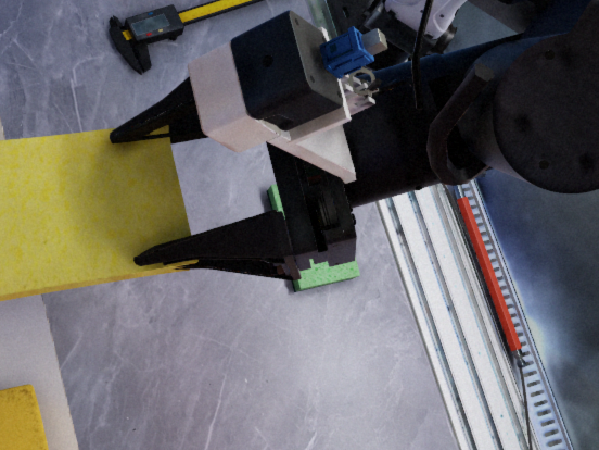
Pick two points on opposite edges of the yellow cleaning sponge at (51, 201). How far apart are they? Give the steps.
Physical size ≈ 7.4 cm
Edges: (40, 137), (66, 288)
Size in pixels = √((66 - 40)² + (288 - 137)²) = 153 px
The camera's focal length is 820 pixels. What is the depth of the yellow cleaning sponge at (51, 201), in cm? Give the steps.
Depth = focal length · physical size / size in pixels = 820 · 7.4 / 153 = 39.7 cm
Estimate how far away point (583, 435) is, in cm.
89.8
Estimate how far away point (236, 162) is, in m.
0.883
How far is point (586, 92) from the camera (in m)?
0.287
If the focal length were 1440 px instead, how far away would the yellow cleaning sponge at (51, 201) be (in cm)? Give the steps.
Depth = focal length · physical size / size in pixels = 1440 · 7.4 / 153 = 69.6 cm
